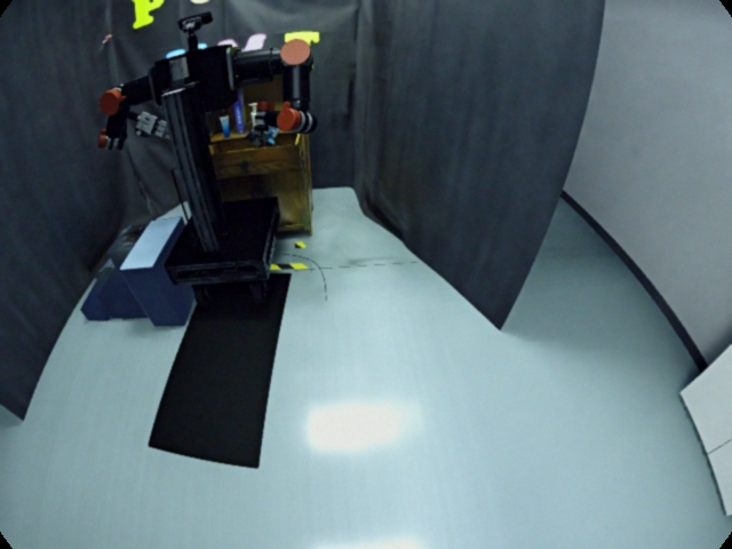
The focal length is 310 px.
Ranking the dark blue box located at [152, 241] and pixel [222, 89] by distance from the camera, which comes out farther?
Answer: Comparing how far the dark blue box located at [152, 241] and pixel [222, 89] are from the camera, the farther is the dark blue box located at [152, 241].
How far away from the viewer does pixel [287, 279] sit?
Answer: The camera is separated from pixel [287, 279] by 1.73 m.
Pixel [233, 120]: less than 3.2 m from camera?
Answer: Yes
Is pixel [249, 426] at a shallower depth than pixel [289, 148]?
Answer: Yes
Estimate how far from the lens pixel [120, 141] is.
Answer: The distance from the camera to pixel [120, 141] comes out to 1.18 m.
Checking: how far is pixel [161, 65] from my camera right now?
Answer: The depth at pixel [161, 65] is 0.86 m.
